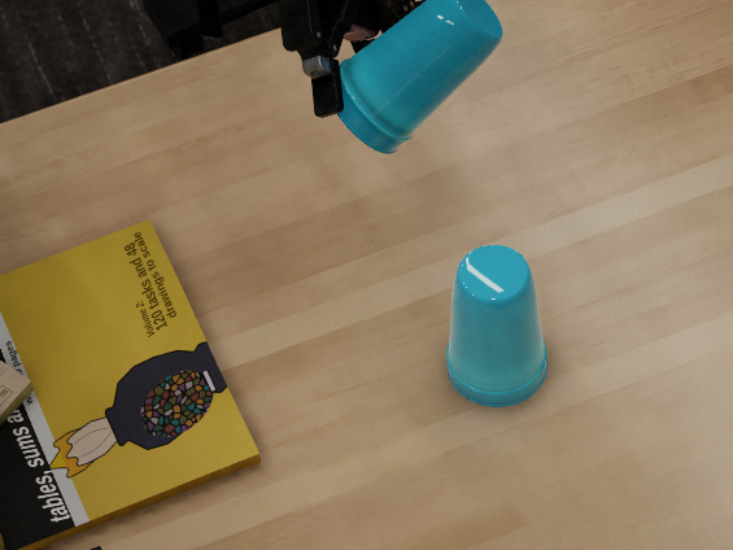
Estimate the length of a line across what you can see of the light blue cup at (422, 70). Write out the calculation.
True span ≈ 6.3 cm
Opposite edges: (384, 32), (448, 96)
Span in pixels = √((448 − 384)² + (96 − 32)²) = 91 px
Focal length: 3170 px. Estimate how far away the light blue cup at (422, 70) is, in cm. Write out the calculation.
Depth = focal length × true span / span in pixels = 3170 × 6.3 / 91 = 219.5 cm
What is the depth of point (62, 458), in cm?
226.6
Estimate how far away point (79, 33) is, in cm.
381.0
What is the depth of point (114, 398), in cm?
229.3
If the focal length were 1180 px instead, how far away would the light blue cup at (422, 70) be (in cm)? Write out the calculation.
Depth = focal length × true span / span in pixels = 1180 × 6.3 / 91 = 81.7 cm
